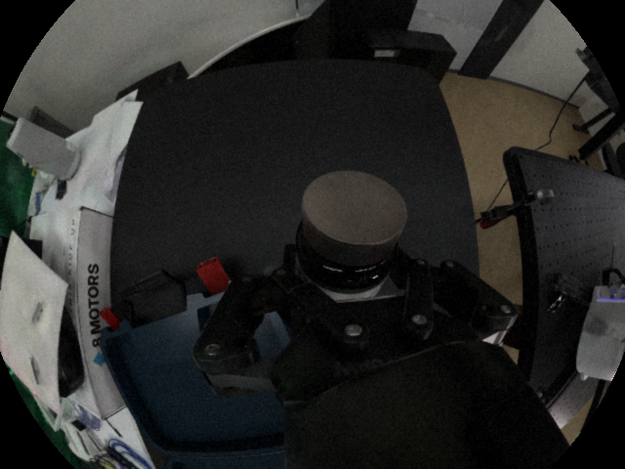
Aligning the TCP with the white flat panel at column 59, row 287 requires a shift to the left.
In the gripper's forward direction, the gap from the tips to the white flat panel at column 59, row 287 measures 20 mm.
